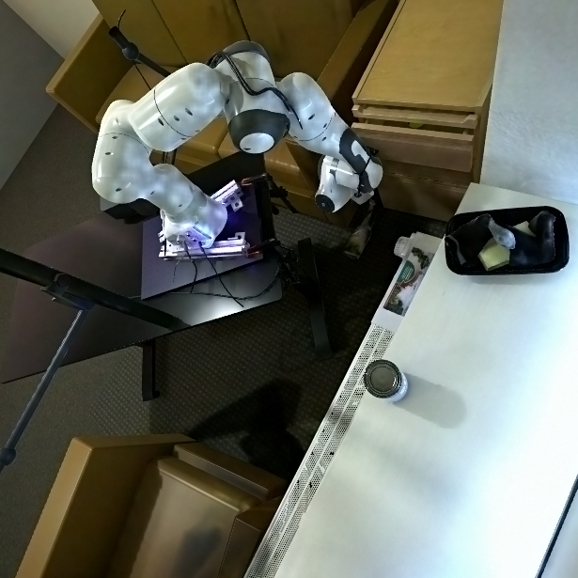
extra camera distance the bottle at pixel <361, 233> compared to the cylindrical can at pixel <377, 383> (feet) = 3
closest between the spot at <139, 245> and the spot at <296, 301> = spot at <139, 245>
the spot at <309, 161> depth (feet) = 4
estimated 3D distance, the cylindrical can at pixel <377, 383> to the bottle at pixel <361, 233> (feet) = 4
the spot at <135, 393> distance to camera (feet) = 7
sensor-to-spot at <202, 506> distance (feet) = 4
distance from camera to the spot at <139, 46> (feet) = 7
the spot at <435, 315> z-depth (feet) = 3
